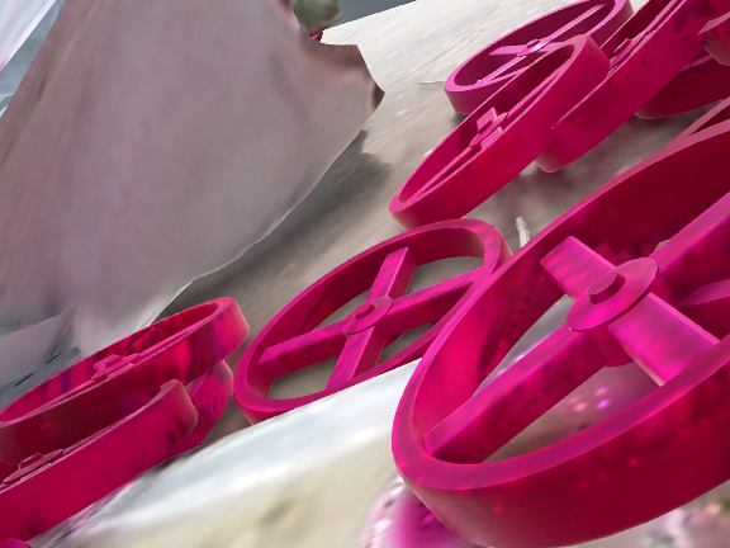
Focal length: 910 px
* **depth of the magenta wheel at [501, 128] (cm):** 21.9
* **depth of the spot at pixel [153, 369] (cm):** 18.6
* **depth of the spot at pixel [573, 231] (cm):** 13.3
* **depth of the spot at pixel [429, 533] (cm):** 10.2
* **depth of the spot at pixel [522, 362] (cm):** 10.9
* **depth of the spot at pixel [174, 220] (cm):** 26.0
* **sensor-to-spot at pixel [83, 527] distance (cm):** 15.3
